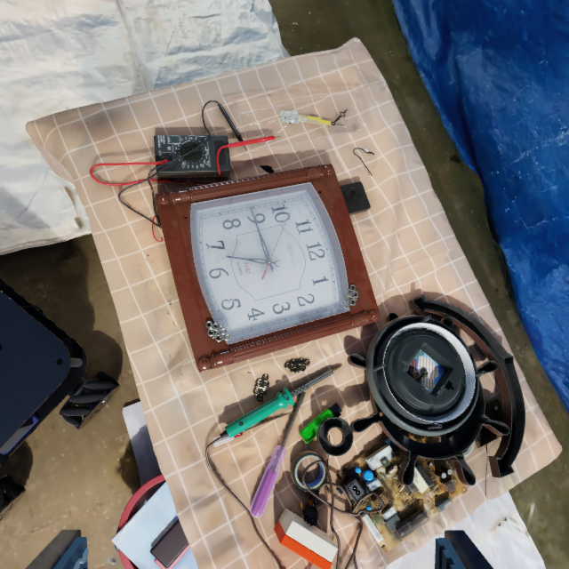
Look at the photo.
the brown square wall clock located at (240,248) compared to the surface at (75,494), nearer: the brown square wall clock located at (240,248)
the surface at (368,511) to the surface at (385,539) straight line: 6cm
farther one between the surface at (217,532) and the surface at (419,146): the surface at (419,146)
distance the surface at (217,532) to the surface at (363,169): 67cm
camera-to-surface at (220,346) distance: 62cm
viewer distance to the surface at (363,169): 78cm
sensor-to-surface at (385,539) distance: 63cm
